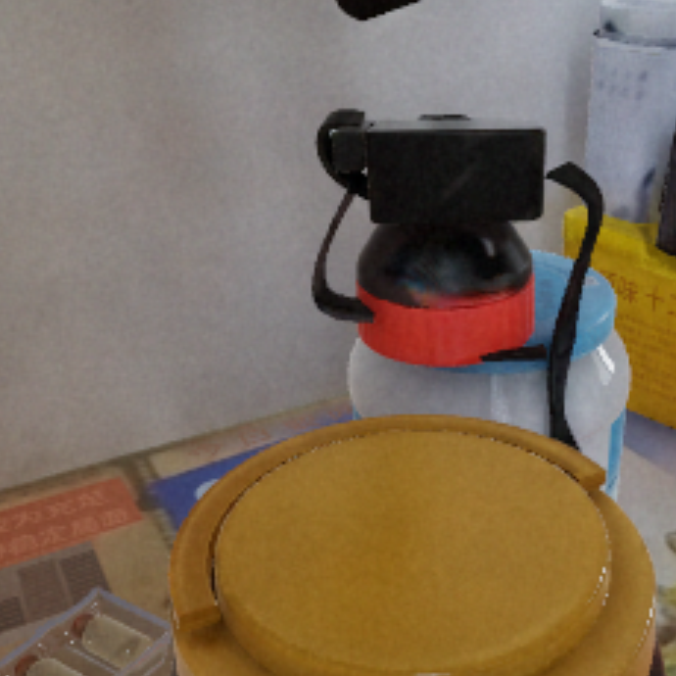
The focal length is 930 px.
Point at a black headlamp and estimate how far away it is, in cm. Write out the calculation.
Location: (436, 263)
Opposite edges: (429, 115), (429, 367)
Size in the image = 367 - 115 = 252 px
Physical size ≈ 10.7 cm
Distance from the camera = focal length × physical size / size in the image = 930 × 10.7 / 252 = 39.5 cm
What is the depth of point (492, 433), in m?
0.280
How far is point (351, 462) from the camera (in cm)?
26.6
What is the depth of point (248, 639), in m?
0.211
